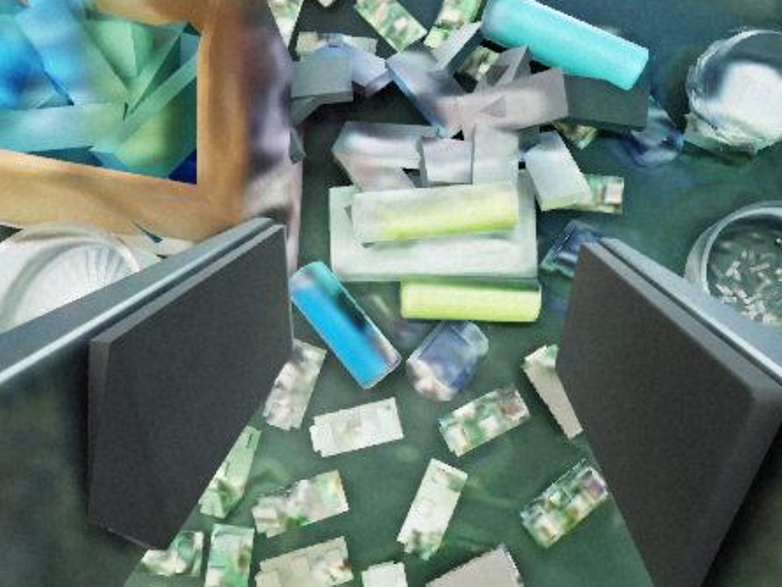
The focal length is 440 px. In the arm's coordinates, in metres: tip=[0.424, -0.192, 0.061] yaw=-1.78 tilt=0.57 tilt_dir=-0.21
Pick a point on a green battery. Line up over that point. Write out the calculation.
Green battery: pixel (515, 289)
Going straight down, the gripper lands at: (425, 338)
Error right in the image ~ 0.030 m
Error up in the image ~ 0.018 m
Image right, in the arm's axes = (cos(yaw), sin(yaw)) = (cos(-1.78), sin(-1.78)) = (-0.208, -0.978)
Image up, in the arm's axes = (-sin(yaw), cos(yaw)) = (0.978, -0.208)
Move = error right * image right + error up * image up = 0.030 * (-0.208, -0.978) + 0.018 * (0.978, -0.208) = (0.011, -0.033) m
New position = tip + move = (0.424, -0.192) + (0.011, -0.033) = (0.435, -0.225) m
Length of the move = sqrt(0.011**2 + (-0.033)**2) = 0.035 m
Lined up before moving (within 0.02 m)? 0.035 >= 0.02, so no
